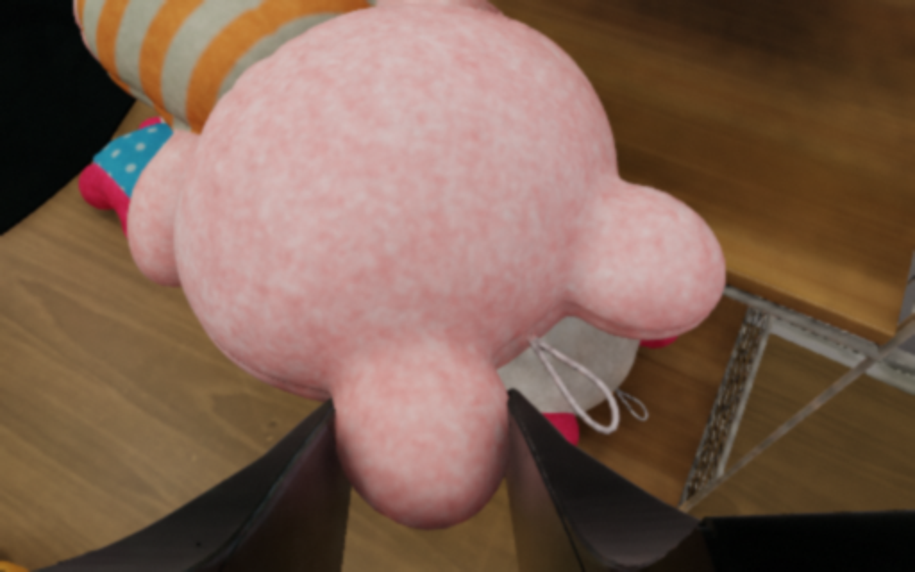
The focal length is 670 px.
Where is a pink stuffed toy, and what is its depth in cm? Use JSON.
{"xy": [283, 172], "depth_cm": 12.8}
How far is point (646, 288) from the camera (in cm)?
13.9
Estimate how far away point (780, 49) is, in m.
0.274
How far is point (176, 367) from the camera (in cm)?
48.0
